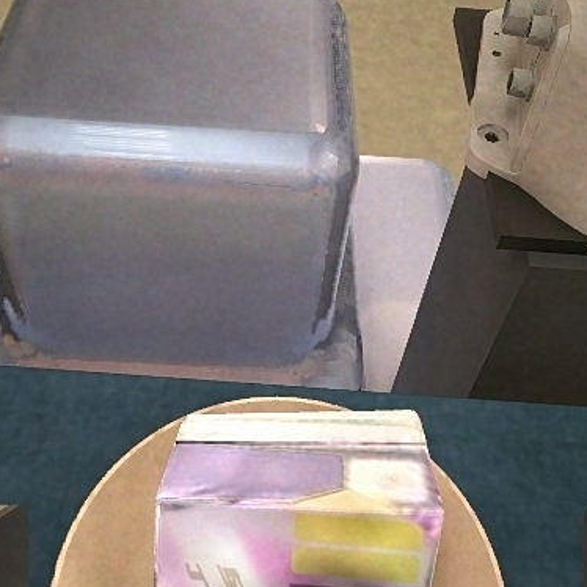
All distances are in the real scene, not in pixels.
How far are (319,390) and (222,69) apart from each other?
19.2 centimetres

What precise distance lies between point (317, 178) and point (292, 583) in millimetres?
234

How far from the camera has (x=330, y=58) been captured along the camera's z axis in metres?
0.427

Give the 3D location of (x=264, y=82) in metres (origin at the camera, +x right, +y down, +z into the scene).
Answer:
(-0.015, -0.111, 0.404)

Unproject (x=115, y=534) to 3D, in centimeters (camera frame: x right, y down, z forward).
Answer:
(-5.2, 7.0, 22.4)

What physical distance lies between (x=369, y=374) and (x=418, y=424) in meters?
0.516

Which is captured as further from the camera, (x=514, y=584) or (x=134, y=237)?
(x=134, y=237)

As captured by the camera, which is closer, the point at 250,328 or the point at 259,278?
the point at 259,278

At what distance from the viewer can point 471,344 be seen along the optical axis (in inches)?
17.89

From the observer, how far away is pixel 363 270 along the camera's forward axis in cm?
80.2

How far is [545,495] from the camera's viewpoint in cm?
28.7

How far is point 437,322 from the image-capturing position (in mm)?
547

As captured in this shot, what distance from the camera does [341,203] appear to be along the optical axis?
1.317 feet

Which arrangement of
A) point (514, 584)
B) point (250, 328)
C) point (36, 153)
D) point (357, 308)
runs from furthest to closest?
point (357, 308) → point (250, 328) → point (36, 153) → point (514, 584)

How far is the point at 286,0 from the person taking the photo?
457mm

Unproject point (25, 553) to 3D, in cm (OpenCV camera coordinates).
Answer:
(-4.1, 3.9, 11.7)

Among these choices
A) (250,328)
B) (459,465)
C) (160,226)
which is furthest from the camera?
(250,328)

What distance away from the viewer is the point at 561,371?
0.432m

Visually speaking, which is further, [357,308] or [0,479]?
[357,308]

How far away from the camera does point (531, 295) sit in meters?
0.381

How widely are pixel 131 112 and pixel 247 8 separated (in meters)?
0.115

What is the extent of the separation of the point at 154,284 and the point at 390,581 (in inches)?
11.14

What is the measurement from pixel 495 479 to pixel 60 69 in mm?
291
